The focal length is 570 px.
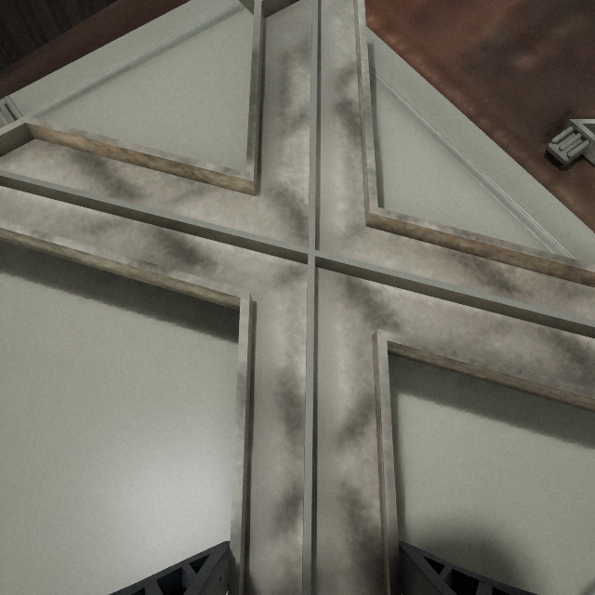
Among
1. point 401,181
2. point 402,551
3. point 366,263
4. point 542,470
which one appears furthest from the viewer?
point 401,181

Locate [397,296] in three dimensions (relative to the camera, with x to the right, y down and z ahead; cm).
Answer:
(2.3, 0.0, 13.3)

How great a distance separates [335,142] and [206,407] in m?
0.080

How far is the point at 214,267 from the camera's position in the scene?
13.6cm

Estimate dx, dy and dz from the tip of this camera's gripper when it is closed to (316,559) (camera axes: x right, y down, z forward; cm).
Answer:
(0.1, 0.2, 0.1)

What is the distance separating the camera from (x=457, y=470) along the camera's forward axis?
15.3cm

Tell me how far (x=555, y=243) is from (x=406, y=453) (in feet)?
0.266

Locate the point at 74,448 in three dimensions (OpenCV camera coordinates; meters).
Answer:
(-0.061, 0.041, 0.155)

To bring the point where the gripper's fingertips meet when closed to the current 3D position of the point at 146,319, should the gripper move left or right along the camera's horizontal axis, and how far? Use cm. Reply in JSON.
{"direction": "left", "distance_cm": 4.8}

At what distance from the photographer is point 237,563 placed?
0.105 m

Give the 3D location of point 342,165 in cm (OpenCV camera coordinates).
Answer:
(1.2, -3.4, 14.7)

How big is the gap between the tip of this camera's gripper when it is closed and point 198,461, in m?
0.053

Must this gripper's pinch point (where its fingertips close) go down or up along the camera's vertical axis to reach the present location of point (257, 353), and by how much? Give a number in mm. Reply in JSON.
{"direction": "up", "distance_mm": 37}

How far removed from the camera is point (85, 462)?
0.154 metres

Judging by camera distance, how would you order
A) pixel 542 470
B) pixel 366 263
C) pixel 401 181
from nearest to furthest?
pixel 366 263
pixel 542 470
pixel 401 181

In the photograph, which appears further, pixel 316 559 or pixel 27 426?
pixel 27 426

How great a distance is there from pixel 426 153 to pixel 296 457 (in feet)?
0.391

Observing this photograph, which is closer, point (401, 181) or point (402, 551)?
point (402, 551)

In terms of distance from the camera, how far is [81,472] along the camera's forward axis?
6.02 inches

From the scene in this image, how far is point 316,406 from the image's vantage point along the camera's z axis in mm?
123

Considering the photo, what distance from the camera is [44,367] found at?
0.164 metres

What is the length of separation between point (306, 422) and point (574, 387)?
5.6cm

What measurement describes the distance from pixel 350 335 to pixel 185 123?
110mm

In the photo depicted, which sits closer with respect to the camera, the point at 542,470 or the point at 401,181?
the point at 542,470

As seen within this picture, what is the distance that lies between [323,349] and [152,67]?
0.452 ft

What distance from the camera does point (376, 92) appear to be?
0.203m

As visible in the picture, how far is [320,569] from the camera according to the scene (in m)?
0.110
